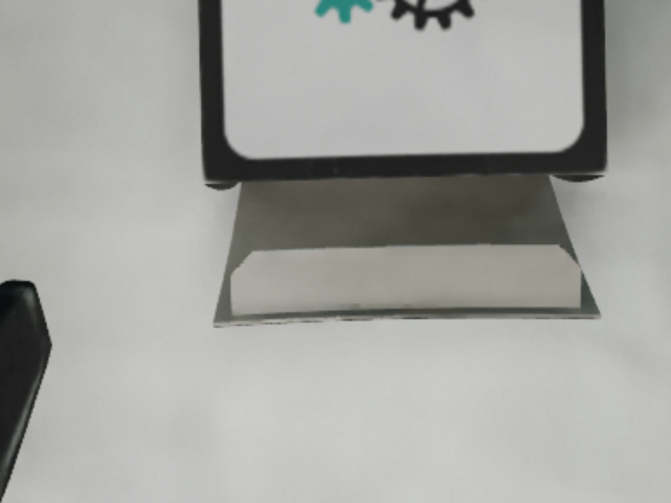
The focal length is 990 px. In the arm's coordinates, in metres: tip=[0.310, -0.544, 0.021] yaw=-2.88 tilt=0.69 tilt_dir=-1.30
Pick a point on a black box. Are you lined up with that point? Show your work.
Black box: at (344, 4)
Going straight down, the gripper lands at: (364, 281)
Gap right in the image ≈ -0.003 m
Gap up in the image ≈ 0.040 m
Image right, in the arm's axes = (cos(yaw), sin(yaw)) = (cos(-2.88), sin(-2.88)) = (-0.966, -0.259)
Image up, in the arm's axes = (-sin(yaw), cos(yaw)) = (0.259, -0.966)
Move = gap right × image right + gap up × image up = -0.003 × (-0.966, -0.259) + 0.040 × (0.259, -0.966) = (0.013, -0.038) m
New position = tip + move = (0.310, -0.544) + (0.013, -0.038) = (0.323, -0.582) m
Distance to move = √(0.013² + (-0.038)²) = 0.040 m
Lined up (within 0.02 m)? 0.040 ≥ 0.02, so no
